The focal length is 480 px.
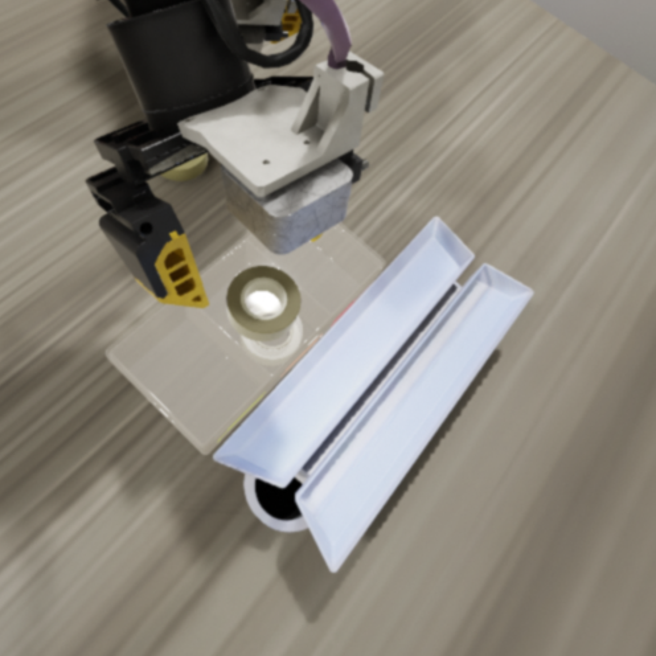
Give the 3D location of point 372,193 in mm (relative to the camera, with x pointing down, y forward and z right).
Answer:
(-140, 495, 46)

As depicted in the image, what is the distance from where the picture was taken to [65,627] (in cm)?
31.6

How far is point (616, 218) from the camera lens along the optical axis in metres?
0.55

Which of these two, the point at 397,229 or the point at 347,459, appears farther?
the point at 397,229

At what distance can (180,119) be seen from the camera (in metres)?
0.21

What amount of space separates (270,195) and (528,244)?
1.335 ft

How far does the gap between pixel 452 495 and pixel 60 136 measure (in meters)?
0.49

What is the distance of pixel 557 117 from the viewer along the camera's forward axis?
23.35 inches

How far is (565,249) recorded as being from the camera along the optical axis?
51.9cm

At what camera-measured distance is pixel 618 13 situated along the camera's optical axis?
1.61 m

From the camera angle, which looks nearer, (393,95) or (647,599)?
(647,599)

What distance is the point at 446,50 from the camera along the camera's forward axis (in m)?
0.60

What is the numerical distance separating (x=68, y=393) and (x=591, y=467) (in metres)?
0.45

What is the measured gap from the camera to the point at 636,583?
40.6cm

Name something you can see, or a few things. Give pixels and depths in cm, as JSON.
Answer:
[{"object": "olive tape roll", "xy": [278, 282], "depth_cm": 35.5}]

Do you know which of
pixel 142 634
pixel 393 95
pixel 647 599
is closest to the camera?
pixel 142 634

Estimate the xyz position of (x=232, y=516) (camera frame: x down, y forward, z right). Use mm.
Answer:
(141, 360, -73)

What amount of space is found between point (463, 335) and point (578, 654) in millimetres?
254
